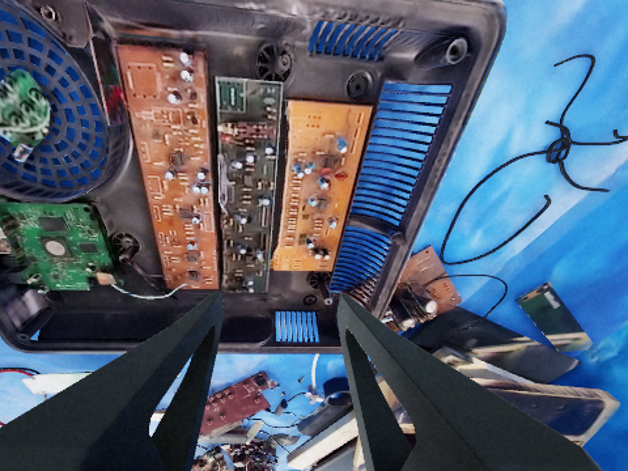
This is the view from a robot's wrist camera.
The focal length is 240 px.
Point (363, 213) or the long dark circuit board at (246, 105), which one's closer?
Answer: the long dark circuit board at (246, 105)
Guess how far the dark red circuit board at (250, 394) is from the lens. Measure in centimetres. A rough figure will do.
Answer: roughly 35 centimeters
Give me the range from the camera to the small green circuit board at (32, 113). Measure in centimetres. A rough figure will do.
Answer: roughly 13 centimeters
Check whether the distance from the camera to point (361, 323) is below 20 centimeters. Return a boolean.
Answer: true
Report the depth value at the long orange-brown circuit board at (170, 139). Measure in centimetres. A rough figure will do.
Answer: roughly 17 centimeters
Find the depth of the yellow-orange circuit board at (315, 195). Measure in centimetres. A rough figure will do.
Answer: roughly 21 centimeters
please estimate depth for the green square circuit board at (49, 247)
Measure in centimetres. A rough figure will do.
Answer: roughly 17 centimeters
